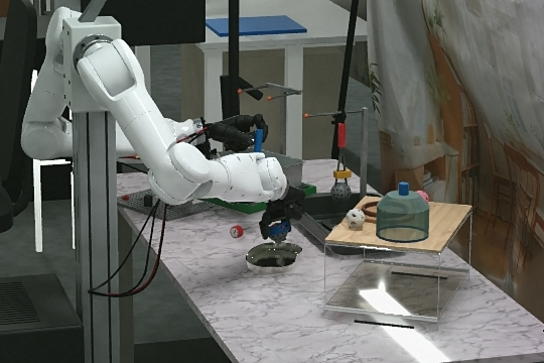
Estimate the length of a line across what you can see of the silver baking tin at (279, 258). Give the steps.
Physical span ≈ 12.8 cm
Edges: (245, 258), (299, 258)
Span in pixels = 299 - 245 = 54 px
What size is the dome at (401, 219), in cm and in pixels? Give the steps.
Physical span ≈ 13.0 cm
Edges: (401, 242), (403, 182)
Span in pixels = √((403 - 401)² + (242 - 182)²) = 60 px
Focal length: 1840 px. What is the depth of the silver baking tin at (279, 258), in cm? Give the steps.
Distance = focal length · physical span / span in pixels = 1840 · 12.8 / 54 = 436.1 cm
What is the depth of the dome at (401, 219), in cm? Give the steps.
Distance = focal length · physical span / span in pixels = 1840 · 13.0 / 60 = 398.7 cm
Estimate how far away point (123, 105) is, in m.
4.018
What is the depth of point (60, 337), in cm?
425.6
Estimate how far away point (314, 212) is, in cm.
475.8
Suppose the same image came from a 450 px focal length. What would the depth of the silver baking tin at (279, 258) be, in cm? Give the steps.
Distance = focal length · physical span / span in pixels = 450 · 12.8 / 54 = 106.7 cm
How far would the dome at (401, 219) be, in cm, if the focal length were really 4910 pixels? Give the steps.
Distance = focal length · physical span / span in pixels = 4910 · 13.0 / 60 = 1063.8 cm
